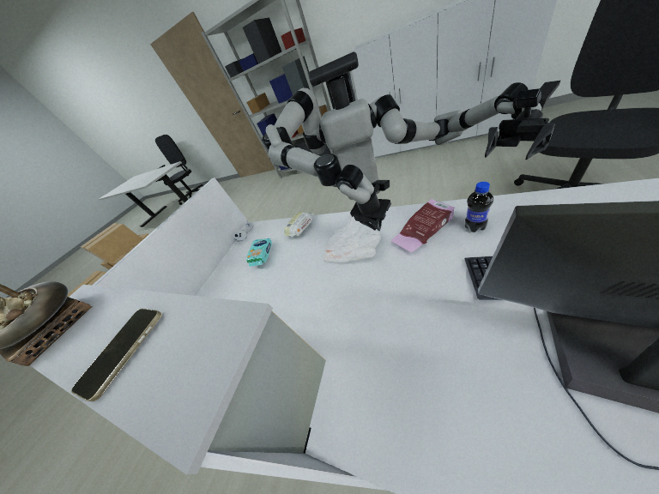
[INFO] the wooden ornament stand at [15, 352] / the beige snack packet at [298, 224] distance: 76.7cm
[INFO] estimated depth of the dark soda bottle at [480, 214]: 59.9cm
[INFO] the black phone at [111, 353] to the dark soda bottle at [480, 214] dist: 88.5cm
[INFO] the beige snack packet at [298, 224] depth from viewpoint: 91.7cm
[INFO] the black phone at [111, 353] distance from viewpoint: 35.7cm
